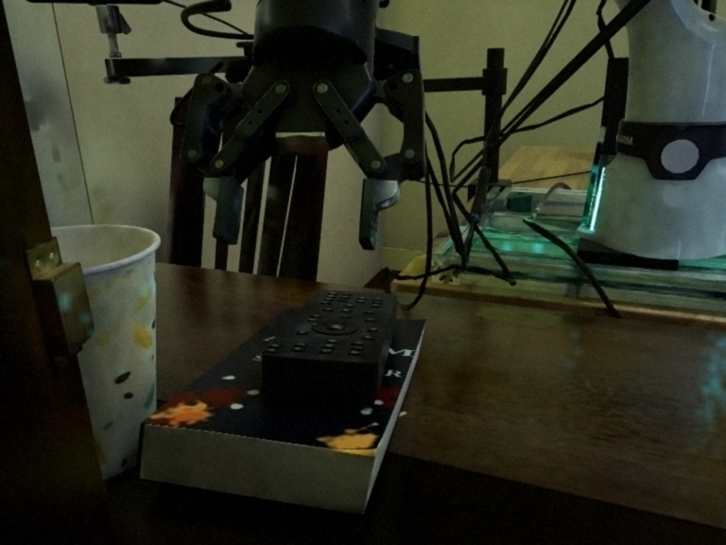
Between pixel <181, 169> and the remote control located at <332, 360>, the one that lies farther from the camera is pixel <181, 169>.
Pixel <175, 168> is farther from the camera than pixel <558, 501> by 80 cm.
Looking through the camera, pixel <581, 380> is about 39 cm away.
The vector from pixel <641, 78> to the remote control located at <332, 360> has a length of 51 cm.
